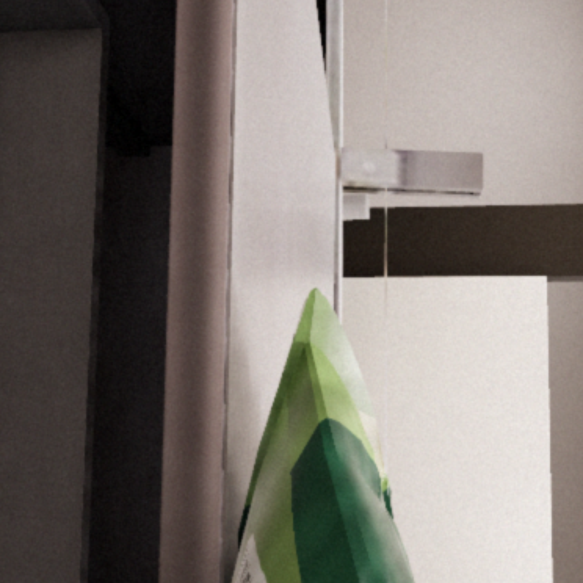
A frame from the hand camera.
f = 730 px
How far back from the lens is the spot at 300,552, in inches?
Close to 6.0 in.
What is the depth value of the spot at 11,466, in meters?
About 0.466 m from the camera.
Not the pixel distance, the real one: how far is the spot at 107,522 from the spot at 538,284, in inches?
I'd say 30.3 in.
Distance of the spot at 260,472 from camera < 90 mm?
No
